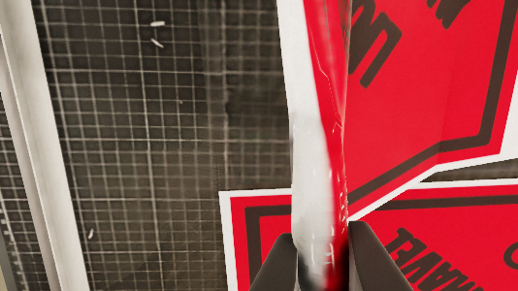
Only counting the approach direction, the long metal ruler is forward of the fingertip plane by 23 cm.
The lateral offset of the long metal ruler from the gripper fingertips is 17 cm left.
